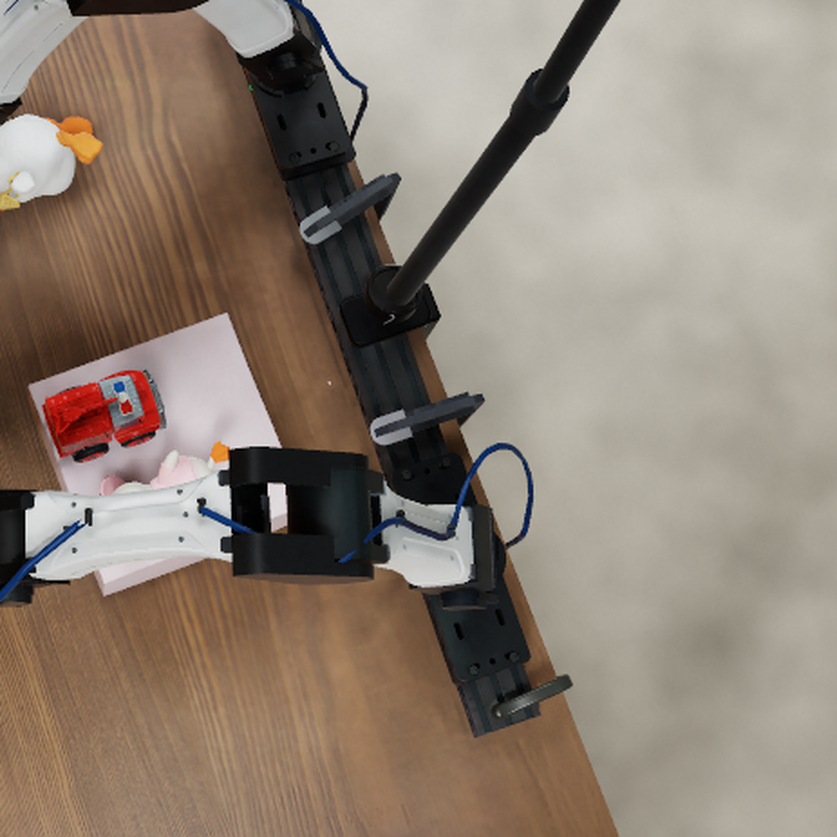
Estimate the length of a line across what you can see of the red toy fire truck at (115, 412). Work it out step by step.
True span ≈ 9.9 cm
Opposite edges: (50, 434), (160, 397)
Span in pixels = sqrt((160 - 50)^2 + (434 - 397)^2) = 116 px
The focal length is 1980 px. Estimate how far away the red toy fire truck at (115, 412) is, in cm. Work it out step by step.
Depth = focal length * true span / span in pixels = 1980 * 9.9 / 116 = 169.0 cm
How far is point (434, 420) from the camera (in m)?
1.818
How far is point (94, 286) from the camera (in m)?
1.849
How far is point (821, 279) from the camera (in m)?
2.702
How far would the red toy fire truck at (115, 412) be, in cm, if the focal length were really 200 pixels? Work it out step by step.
Depth = focal length * true span / span in pixels = 200 * 9.9 / 116 = 17.1 cm
